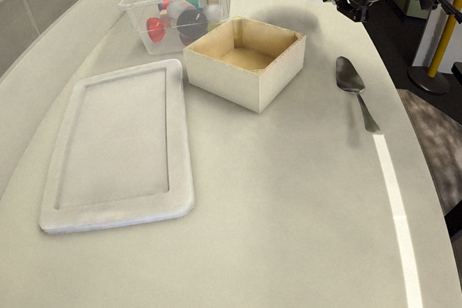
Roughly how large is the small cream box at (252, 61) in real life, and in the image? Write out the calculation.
Actual size ≈ 15.2 cm
Opposite edges: (199, 38), (291, 78)
Apparent size = √((291 − 199)² + (78 − 38)²) = 100 px
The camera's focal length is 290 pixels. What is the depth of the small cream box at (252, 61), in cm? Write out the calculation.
Depth = focal length × actual size / apparent size = 290 × 15.2 / 100 = 44.1 cm
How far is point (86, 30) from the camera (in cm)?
49.2
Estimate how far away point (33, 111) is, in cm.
36.5
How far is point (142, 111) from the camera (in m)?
0.38
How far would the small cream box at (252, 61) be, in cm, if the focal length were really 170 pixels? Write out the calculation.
Depth = focal length × actual size / apparent size = 170 × 15.2 / 100 = 25.8 cm
